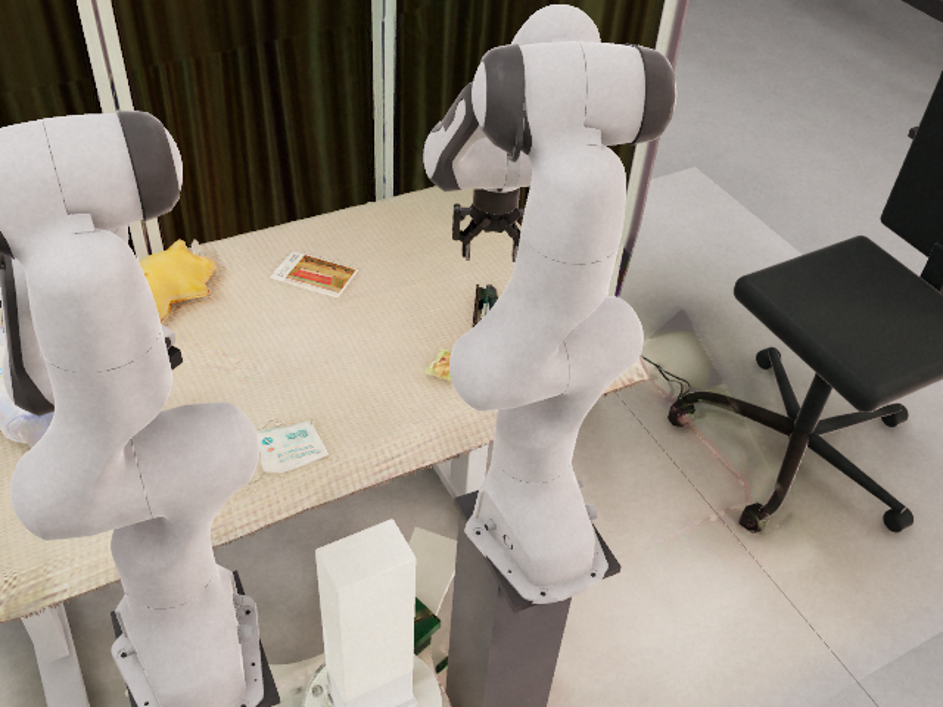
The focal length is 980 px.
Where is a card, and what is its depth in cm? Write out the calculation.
Position in the image: (332, 285)
Endpoints: (280, 265), (349, 284)
Size in the image = sqrt((349 - 280)^2 + (284 - 265)^2) = 72 px
Actual size ≈ 14.1 cm
Depth = focal length * actual size / size in the image = 980 * 14.1 / 72 = 191.9 cm
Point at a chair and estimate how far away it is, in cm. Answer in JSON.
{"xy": [831, 314], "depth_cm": 216.5}
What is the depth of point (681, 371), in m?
2.685
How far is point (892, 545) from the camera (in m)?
2.301
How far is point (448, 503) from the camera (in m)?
2.319
